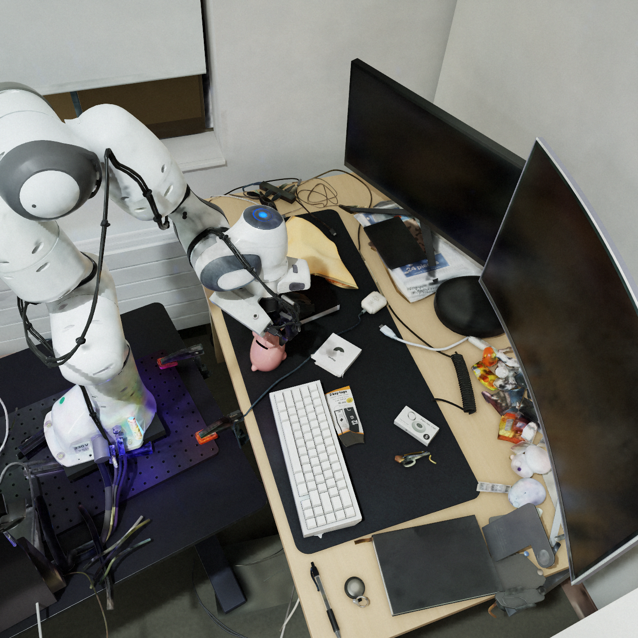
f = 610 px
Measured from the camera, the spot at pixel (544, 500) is 1.3 m away.
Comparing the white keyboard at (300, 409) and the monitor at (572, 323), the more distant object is the white keyboard.
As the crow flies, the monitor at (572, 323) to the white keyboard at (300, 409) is 0.6 m.
